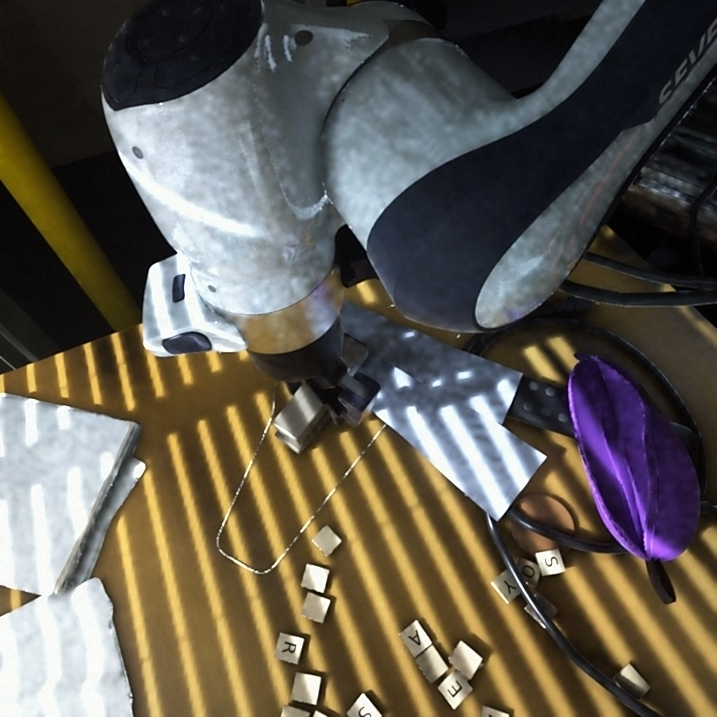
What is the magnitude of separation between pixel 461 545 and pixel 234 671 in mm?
213

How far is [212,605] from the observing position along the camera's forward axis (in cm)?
42.4

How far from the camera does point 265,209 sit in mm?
220

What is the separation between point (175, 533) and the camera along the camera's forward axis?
45.5 centimetres

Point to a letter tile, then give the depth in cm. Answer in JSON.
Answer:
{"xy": [311, 684], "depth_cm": 38.8}

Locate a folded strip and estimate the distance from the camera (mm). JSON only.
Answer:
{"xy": [468, 396], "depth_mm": 503}

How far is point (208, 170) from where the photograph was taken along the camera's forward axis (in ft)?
0.645

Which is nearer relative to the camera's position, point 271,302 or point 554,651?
point 271,302

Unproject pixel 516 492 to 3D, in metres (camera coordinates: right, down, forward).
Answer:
(0.141, 0.119, 0.446)

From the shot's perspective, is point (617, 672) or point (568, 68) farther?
point (617, 672)

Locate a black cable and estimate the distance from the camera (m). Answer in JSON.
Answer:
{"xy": [599, 331], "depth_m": 0.554}

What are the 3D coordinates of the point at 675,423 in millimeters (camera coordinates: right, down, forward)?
(318, 65, 503)

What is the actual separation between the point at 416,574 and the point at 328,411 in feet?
0.562

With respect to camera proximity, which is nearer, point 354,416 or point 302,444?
point 354,416

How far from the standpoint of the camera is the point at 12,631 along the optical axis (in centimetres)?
41.2

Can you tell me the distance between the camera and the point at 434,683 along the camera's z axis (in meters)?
0.391

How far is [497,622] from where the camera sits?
413mm

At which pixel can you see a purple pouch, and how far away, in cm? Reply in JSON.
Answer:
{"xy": [614, 412], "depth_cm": 48.3}

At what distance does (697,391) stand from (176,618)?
1.797ft

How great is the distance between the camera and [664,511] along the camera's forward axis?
401mm

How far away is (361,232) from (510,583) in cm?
33.9
